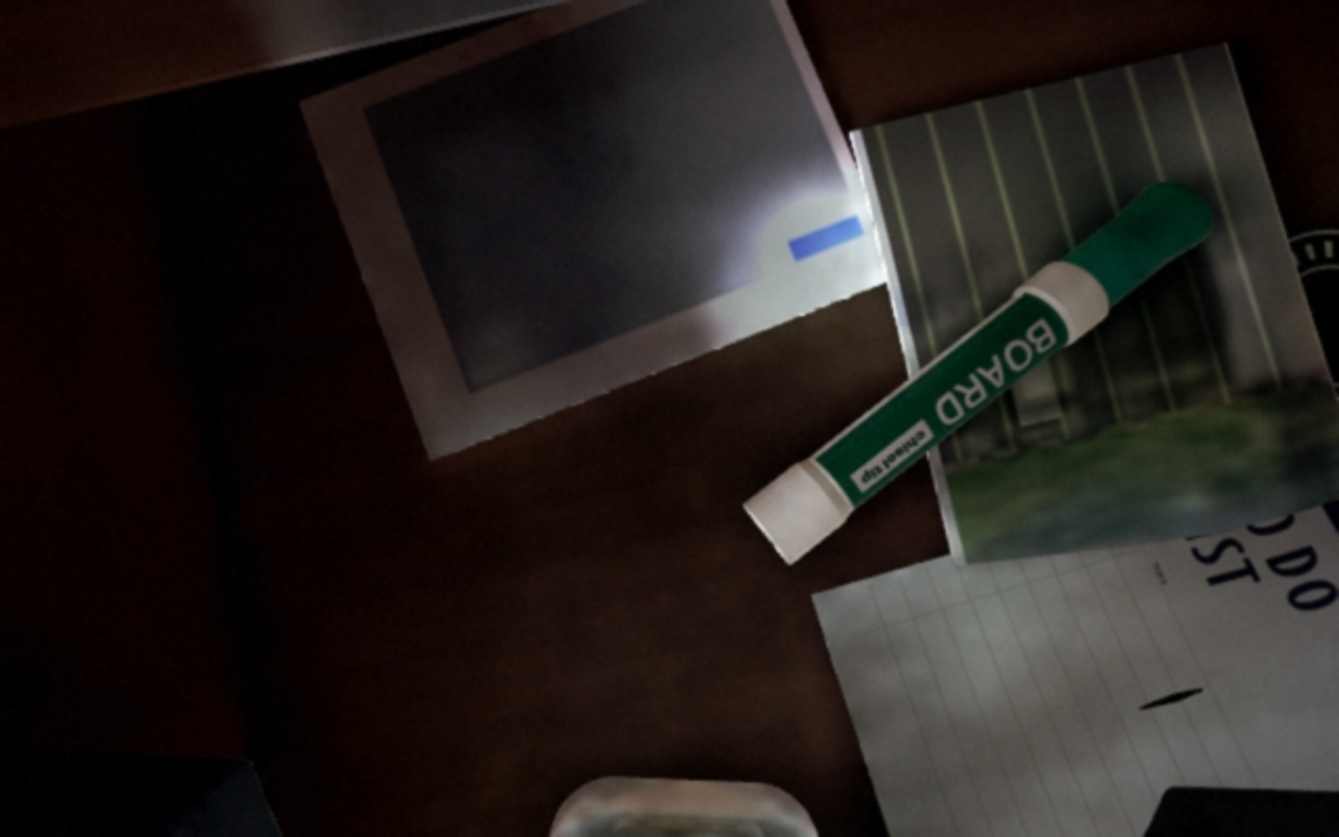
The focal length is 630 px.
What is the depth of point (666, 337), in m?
0.160
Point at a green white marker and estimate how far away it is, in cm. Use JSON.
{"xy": [844, 478], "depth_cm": 14.1}
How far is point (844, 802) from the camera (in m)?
0.154
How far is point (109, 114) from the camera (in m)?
0.153
